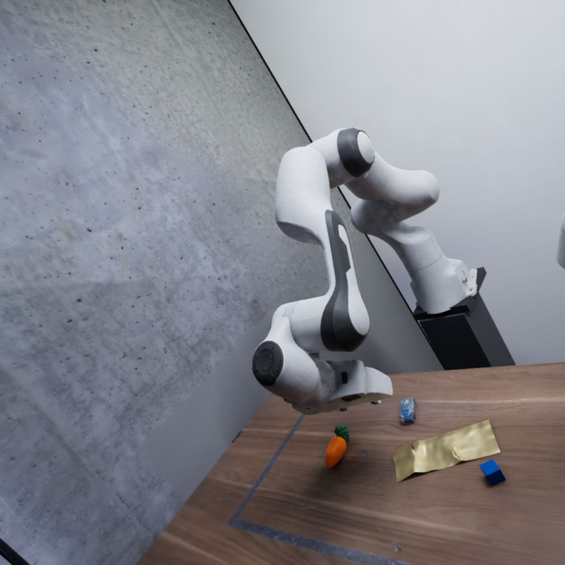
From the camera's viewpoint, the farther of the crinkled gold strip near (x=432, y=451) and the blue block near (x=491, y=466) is the crinkled gold strip.
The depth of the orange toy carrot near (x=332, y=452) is 945 mm.
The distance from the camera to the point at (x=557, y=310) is 1710 mm.
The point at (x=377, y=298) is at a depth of 1947 mm.
